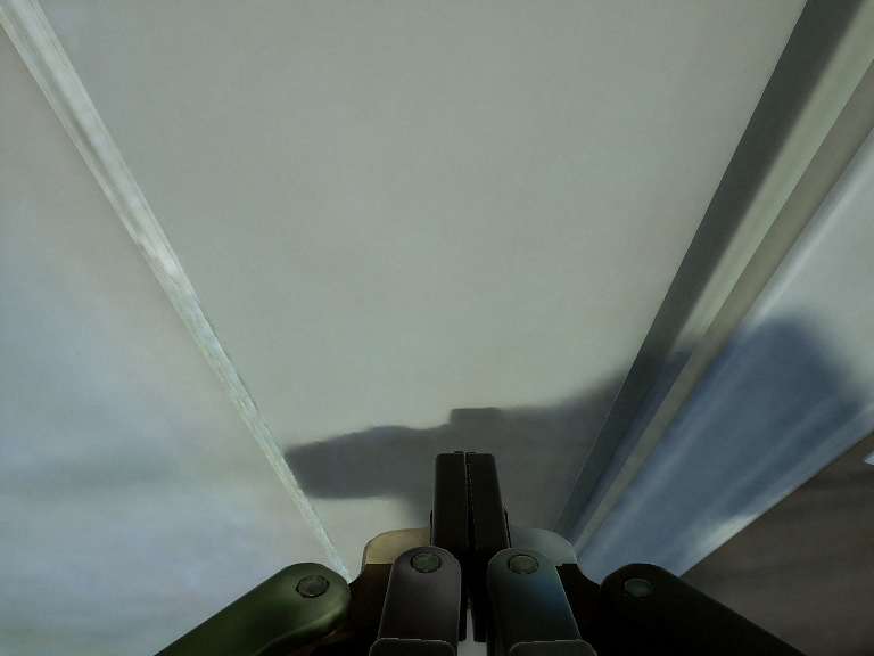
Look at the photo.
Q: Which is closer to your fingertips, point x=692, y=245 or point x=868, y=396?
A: point x=692, y=245
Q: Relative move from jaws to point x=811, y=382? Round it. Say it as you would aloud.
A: three inches to the right, one inch up, one inch forward
